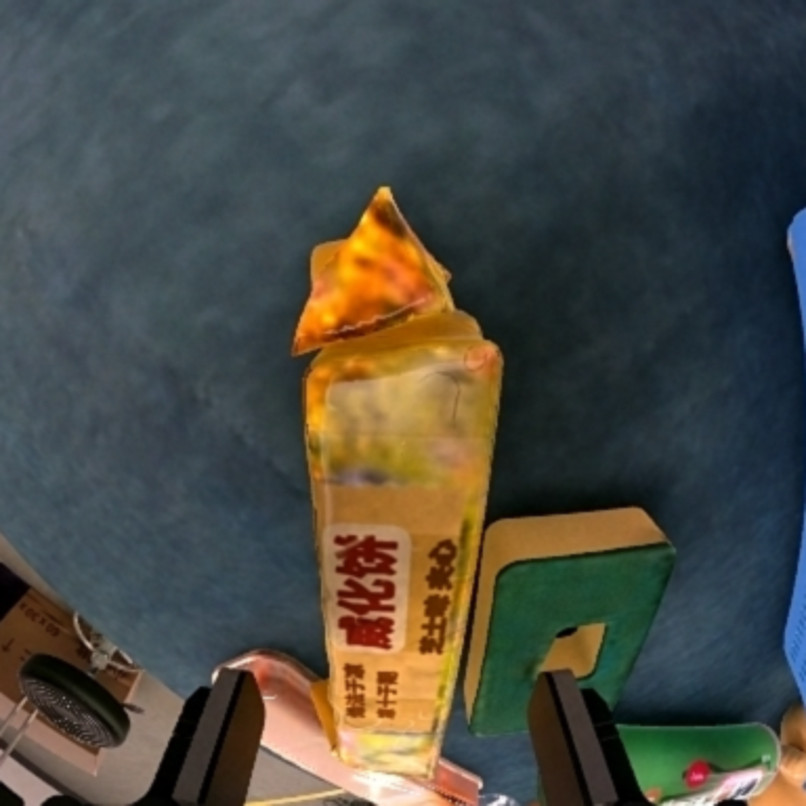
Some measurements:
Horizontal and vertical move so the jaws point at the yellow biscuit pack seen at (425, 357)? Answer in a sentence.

The move is 0.5 cm right and 7.7 cm up.

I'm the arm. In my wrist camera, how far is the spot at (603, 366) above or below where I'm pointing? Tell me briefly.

Estimate: 6.1 cm up.

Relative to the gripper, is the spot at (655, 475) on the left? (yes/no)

No.

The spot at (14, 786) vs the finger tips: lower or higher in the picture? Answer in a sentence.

In the picture, the spot at (14, 786) appears lower than the finger tips.

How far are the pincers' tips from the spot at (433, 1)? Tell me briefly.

20.0 cm from the fingertips.

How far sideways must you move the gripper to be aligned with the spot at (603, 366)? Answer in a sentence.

That's 7.0 cm right.

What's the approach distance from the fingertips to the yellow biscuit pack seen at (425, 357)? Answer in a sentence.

That'd be 1.5 cm.

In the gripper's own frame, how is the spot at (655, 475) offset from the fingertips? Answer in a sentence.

Measured from the fingertips in gripper coordinates, the spot at (655, 475) lies 10.1 cm right, 1.8 cm up and 7.6 cm forward.

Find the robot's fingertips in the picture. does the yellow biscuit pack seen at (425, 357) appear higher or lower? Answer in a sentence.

The yellow biscuit pack seen at (425, 357) is higher in the picture.

